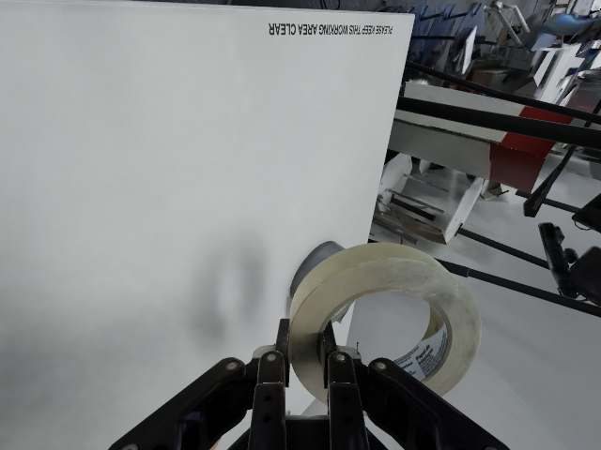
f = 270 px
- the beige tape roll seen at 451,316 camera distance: 15.8 centimetres.
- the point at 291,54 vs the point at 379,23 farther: The point at 379,23.
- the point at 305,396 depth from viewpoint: 60.8 centimetres.
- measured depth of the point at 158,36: 13.7 centimetres.
